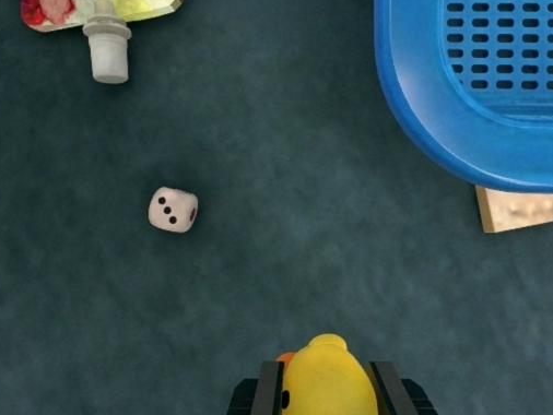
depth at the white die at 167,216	18 cm
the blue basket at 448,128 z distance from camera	9 cm
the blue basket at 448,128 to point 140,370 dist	18 cm
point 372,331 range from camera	20 cm
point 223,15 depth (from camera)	20 cm
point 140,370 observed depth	21 cm
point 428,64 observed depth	9 cm
